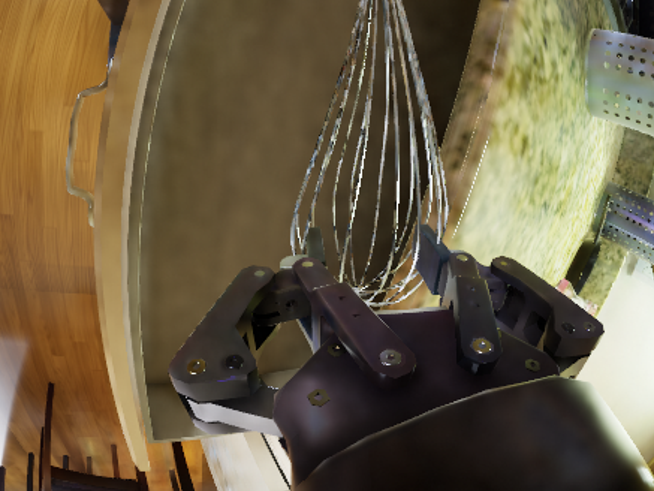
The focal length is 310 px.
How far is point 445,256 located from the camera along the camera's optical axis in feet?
0.431

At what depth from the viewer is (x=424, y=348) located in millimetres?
82

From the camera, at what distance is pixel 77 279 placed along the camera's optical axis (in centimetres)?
86.1

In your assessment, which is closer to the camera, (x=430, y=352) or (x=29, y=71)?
(x=430, y=352)

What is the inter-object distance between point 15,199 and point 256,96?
100.1cm

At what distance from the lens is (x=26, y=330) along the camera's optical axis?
0.798 m

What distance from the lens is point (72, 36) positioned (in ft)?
1.781

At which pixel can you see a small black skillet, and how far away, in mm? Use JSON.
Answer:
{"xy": [581, 268], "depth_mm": 462}

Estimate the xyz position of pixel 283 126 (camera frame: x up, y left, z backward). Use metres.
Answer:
(0.116, 0.042, -0.289)

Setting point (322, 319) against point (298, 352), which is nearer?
point (322, 319)

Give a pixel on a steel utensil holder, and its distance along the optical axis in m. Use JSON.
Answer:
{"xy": [596, 48], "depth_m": 0.213}

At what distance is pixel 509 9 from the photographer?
0.506ft

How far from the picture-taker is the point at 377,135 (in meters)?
0.347

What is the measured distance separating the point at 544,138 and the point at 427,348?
0.268 m

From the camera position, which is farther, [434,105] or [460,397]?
[434,105]

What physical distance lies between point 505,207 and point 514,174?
1.18 inches

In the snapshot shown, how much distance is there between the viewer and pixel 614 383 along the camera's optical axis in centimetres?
47.3

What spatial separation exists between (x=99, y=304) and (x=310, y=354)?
1.127ft

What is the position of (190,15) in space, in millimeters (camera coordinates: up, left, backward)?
(194, 114, -197)
